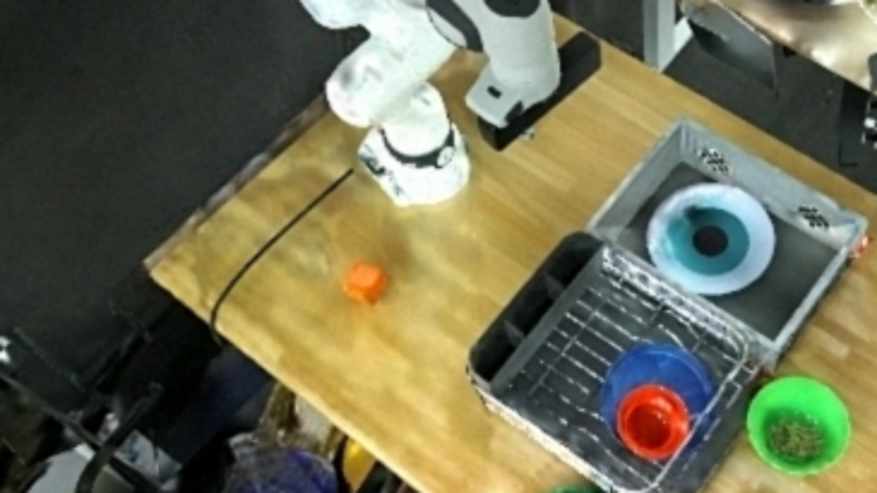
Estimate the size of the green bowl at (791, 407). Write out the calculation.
Physical size: about 16.0 cm
Edge pixels: (747, 425), (849, 425)
Size in the image = 849 - 747 = 102 px
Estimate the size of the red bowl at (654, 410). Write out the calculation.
Physical size: about 11.2 cm
Edge pixels: (653, 385), (653, 458)
Size in the image = 458 - 385 = 73 px
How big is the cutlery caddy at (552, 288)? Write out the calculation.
Physical size: about 31.6 cm
Edge pixels: (476, 382), (595, 236)
Size in the image = sqrt((595 - 476)^2 + (382 - 236)^2) = 188 px
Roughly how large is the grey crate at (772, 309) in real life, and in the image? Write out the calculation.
Physical size: about 39.6 cm
Edge pixels: (634, 169), (821, 302)
Size in the image = sqrt((821 - 634)^2 + (302 - 169)^2) = 229 px
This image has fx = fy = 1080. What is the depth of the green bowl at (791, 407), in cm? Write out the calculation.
Depth = focal length * physical size / size in the image = 1080 * 16.0 / 102 = 169.4 cm
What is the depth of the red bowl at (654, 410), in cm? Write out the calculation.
Depth = focal length * physical size / size in the image = 1080 * 11.2 / 73 = 165.7 cm
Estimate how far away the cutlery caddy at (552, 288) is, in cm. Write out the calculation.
Depth = focal length * physical size / size in the image = 1080 * 31.6 / 188 = 181.5 cm
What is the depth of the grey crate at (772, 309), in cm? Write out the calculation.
Depth = focal length * physical size / size in the image = 1080 * 39.6 / 229 = 186.8 cm
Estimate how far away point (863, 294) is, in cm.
187.4
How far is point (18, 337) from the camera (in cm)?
183.7
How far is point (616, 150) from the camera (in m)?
2.055
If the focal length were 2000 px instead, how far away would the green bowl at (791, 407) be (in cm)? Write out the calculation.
Depth = focal length * physical size / size in the image = 2000 * 16.0 / 102 = 313.7 cm
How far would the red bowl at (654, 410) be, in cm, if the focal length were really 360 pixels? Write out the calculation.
Depth = focal length * physical size / size in the image = 360 * 11.2 / 73 = 55.2 cm
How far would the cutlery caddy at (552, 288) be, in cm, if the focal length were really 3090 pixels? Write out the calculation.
Depth = focal length * physical size / size in the image = 3090 * 31.6 / 188 = 519.4 cm
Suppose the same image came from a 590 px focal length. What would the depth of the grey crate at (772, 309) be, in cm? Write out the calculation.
Depth = focal length * physical size / size in the image = 590 * 39.6 / 229 = 102.0 cm
